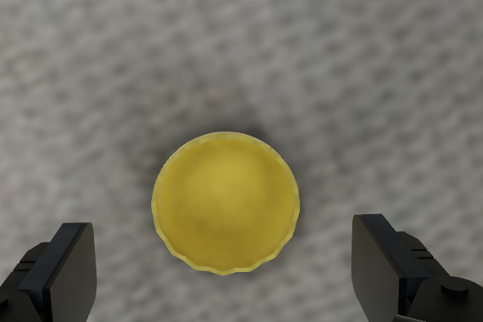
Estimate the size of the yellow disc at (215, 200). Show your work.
True span ≈ 4.7 cm
Edge pixels: (154, 185), (296, 220)
Span in the image = √((296 - 154)² + (220 - 185)²) = 146 px
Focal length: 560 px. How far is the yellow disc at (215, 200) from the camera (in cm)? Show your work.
Depth = focal length · true span / span in the image = 560 · 4.7 / 146 = 18.0 cm
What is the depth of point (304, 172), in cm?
19.7
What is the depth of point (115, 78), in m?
0.19
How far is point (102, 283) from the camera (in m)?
0.20
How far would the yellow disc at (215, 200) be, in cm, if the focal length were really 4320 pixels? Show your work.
Depth = focal length · true span / span in the image = 4320 · 4.7 / 146 = 139.1 cm
